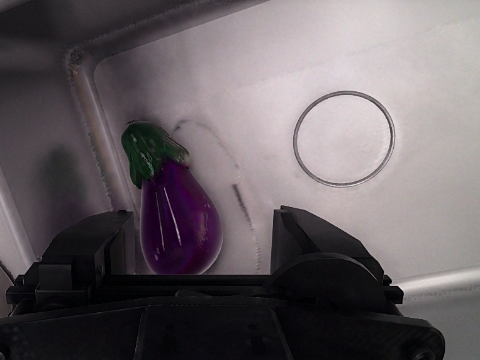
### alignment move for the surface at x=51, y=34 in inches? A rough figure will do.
Left 2 inches, then up 3 inches

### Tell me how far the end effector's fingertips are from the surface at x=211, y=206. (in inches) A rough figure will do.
About 2 inches

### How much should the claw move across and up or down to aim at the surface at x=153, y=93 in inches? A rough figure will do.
Left 1 inch, then up 2 inches

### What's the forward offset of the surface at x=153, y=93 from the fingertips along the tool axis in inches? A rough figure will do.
About 2 inches

